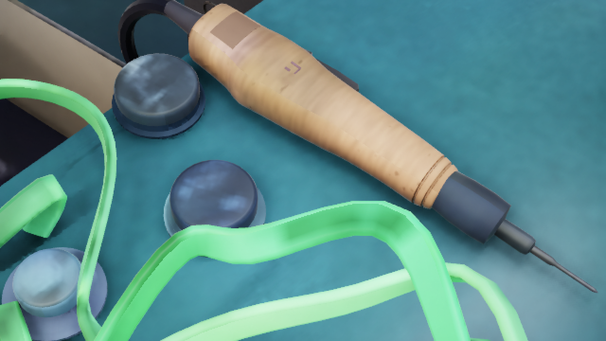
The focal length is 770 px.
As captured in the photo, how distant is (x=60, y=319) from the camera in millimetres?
378

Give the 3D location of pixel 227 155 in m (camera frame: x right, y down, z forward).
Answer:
(-0.044, -0.009, 0.449)

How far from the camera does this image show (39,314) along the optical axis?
37.2 cm

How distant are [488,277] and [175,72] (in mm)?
214

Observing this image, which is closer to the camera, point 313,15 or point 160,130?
point 160,130

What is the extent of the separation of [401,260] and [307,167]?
17.7 cm

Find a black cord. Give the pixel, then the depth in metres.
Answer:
(126, 35), 0.544 metres

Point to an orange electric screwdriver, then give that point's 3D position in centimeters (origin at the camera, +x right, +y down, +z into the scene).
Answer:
(337,105), at (1.9, -3.6, 43.0)

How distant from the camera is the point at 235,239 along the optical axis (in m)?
0.30

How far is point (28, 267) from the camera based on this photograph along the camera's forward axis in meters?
0.38

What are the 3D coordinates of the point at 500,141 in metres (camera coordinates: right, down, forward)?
(0.119, -0.017, 0.466)

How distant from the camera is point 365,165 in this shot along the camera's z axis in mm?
430

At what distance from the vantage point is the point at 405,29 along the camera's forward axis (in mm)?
515

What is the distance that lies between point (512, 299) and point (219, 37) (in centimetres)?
22.1

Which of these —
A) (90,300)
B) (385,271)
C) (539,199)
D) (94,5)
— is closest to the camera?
(90,300)

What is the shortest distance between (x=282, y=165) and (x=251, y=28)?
0.08 m

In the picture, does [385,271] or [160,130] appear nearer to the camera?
[385,271]

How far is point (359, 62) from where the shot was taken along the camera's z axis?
49.6 centimetres

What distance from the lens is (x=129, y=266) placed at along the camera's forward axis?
0.41 meters
